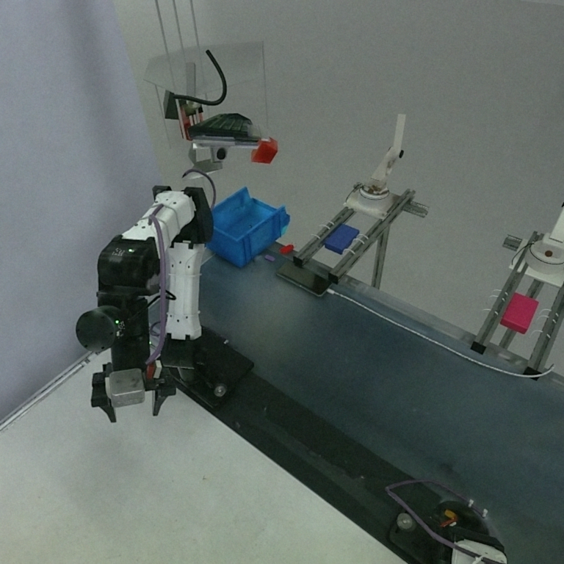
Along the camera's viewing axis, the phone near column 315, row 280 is one hundred twenty centimetres out.
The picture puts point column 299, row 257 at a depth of one hundred twenty-five centimetres.
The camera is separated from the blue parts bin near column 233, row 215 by one hundred thirty-six centimetres.
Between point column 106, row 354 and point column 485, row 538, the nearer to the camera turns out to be point column 485, row 538.
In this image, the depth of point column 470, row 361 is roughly one hundred one centimetres.
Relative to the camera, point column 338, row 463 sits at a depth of eighty-five centimetres.
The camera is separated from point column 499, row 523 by seventy-seven centimetres.
